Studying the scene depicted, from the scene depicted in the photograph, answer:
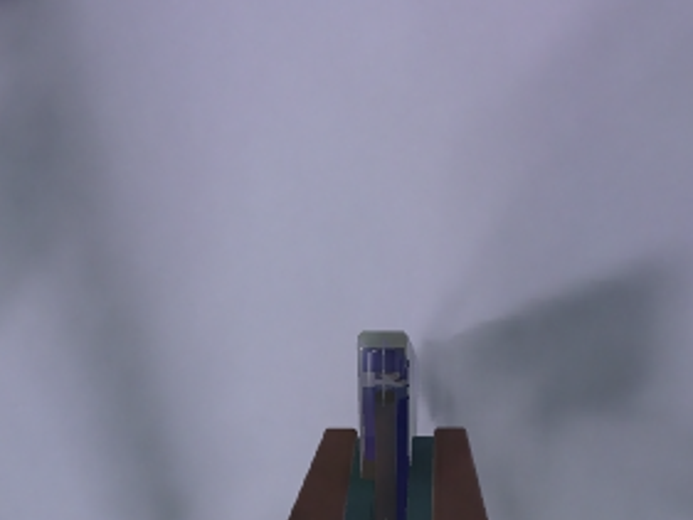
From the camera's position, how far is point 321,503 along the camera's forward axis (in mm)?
176

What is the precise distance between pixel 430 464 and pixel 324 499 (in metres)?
0.02

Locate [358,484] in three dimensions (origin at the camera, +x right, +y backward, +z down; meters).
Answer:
(0.002, -0.183, 0.027)

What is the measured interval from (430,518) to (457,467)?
0.045 feet

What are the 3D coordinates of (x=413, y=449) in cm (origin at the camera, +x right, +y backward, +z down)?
(0.9, -19.4, 2.4)

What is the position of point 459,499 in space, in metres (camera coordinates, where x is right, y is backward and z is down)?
(0.013, -0.176, 0.028)

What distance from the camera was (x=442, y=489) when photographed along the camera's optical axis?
7.05 inches

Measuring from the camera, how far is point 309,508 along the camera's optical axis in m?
0.17

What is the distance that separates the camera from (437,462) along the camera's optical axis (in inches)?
7.39

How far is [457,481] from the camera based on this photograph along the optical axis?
18.1 centimetres

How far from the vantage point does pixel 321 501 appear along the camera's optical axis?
0.18 metres

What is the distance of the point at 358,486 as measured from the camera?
183 mm

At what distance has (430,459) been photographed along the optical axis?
7.50 inches

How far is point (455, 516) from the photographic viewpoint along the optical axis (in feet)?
0.56
